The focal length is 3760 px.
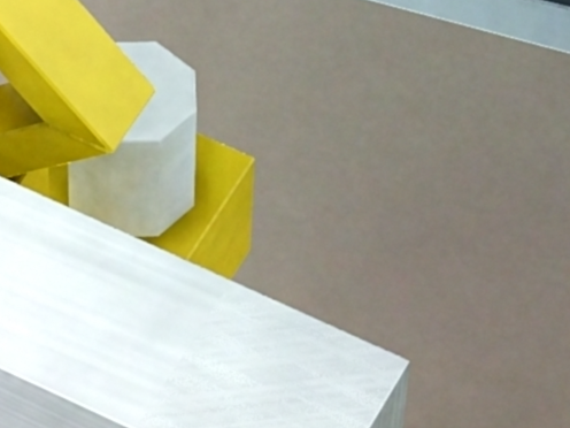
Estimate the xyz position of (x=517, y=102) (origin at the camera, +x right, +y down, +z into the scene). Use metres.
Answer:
(0.061, -0.029, 0.981)

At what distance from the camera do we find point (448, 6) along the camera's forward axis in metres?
1.193

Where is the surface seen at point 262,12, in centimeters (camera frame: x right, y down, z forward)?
(-0.6, -5.3, 99.5)

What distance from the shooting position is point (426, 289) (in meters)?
0.946

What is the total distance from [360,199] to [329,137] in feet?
0.069

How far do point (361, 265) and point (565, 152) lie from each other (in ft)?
0.213

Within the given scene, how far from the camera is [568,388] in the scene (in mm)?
930

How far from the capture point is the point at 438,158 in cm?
96.9

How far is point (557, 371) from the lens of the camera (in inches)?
36.72

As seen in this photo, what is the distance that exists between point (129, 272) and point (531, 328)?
574 mm

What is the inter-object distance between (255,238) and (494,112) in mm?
75

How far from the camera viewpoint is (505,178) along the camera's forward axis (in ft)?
3.170

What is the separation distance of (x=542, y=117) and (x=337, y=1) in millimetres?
65

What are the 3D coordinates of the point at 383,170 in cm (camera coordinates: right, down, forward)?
(2.5, -1.1, 96.6)

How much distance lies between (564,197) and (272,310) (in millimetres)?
599

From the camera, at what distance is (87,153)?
0.406m

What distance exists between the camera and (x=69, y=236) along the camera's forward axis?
373 mm

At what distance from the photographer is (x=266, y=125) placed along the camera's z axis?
974mm
